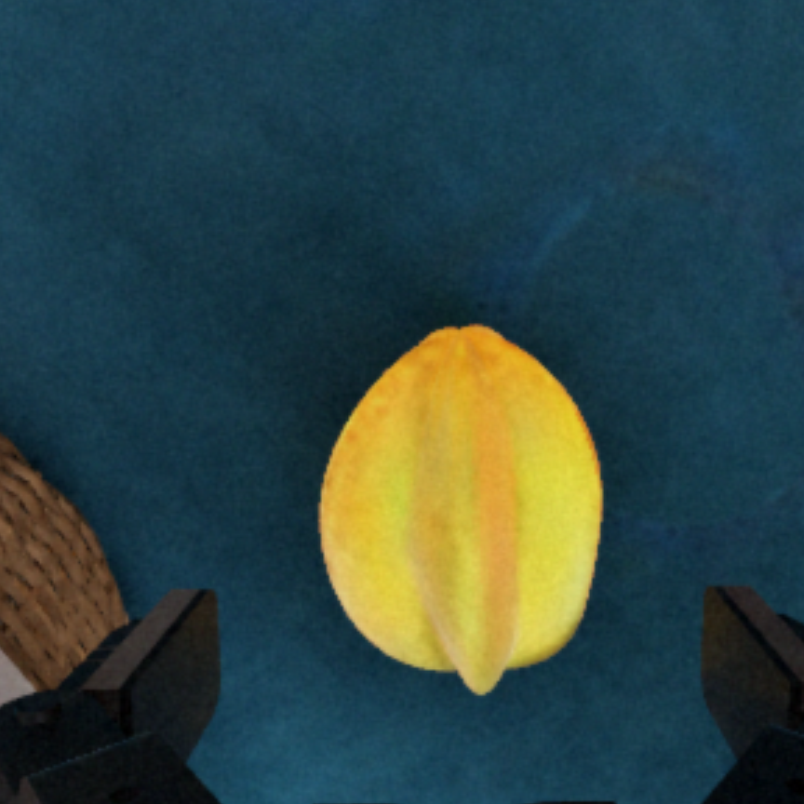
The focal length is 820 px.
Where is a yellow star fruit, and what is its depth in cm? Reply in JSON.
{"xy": [506, 464], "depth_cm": 18.7}
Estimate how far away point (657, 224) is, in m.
0.216
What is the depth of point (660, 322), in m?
0.226
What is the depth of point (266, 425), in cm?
23.4
